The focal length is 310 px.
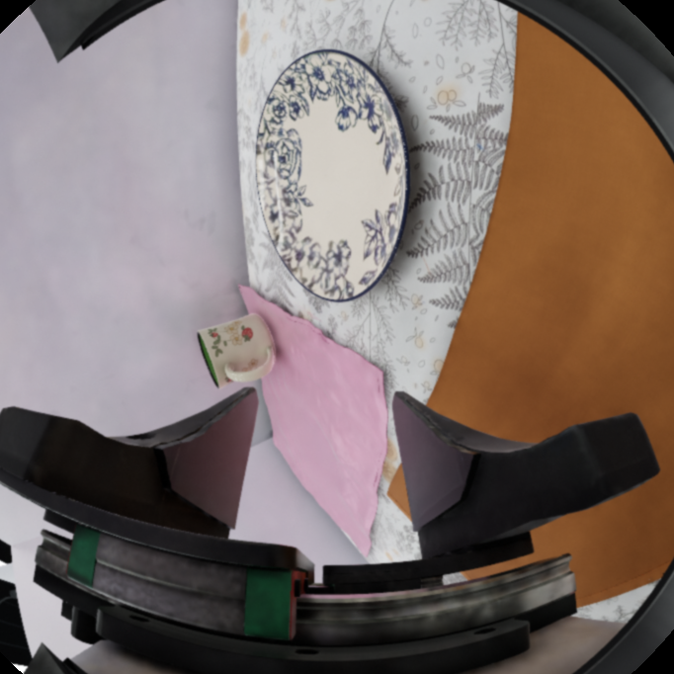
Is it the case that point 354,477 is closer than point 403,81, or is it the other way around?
point 403,81

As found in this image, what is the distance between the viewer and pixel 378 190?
199mm

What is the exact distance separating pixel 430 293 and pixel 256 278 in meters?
0.341

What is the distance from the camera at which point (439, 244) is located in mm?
184

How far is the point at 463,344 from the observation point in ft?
0.625

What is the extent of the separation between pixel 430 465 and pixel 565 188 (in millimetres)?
134

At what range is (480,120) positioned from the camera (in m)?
0.126

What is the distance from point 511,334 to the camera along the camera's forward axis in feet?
0.519

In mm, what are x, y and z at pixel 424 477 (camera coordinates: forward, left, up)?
(100, -31, -50)

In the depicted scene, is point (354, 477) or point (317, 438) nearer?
point (354, 477)

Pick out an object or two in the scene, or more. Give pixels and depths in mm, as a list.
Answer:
- cream plate (320, 113): 212 mm
- pink cloth placemat (335, 444): 410 mm
- cream mug (249, 338): 472 mm

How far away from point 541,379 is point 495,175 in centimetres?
11.4

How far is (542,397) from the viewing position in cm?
15.1

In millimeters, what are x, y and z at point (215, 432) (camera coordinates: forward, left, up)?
(95, 40, -32)

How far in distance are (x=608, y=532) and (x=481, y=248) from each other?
0.202m

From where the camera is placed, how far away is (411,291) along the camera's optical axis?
0.720ft

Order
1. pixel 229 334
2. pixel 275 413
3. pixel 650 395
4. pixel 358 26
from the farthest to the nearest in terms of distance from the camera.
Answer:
1. pixel 275 413
2. pixel 229 334
3. pixel 358 26
4. pixel 650 395

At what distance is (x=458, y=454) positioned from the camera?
7.4 cm
